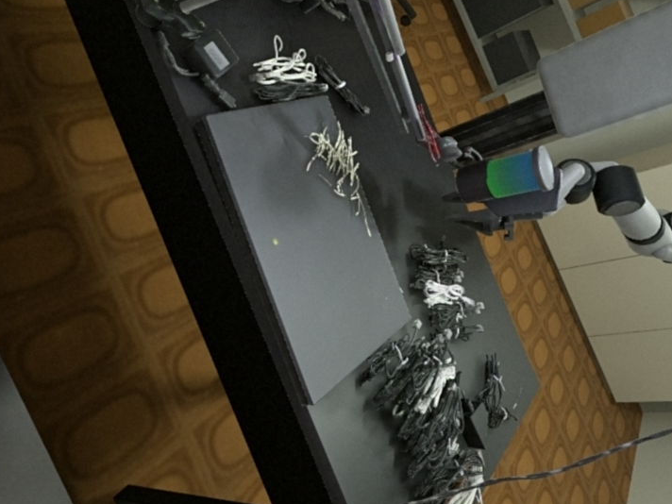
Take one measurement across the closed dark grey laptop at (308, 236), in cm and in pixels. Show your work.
True size ≈ 35.8 cm
Opposite edges: (260, 106), (357, 366)
Apparent size = sqrt((357 - 260)^2 + (366 - 106)^2) = 278 px
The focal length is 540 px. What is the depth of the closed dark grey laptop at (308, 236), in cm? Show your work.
Distance from the camera = focal length * true size / apparent size = 540 * 35.8 / 278 = 69.5 cm
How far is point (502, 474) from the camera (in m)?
2.177
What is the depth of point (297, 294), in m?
0.650
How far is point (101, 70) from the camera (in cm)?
78.1
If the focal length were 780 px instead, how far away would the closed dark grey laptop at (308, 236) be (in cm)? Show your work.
Distance from the camera = focal length * true size / apparent size = 780 * 35.8 / 278 = 100.4 cm
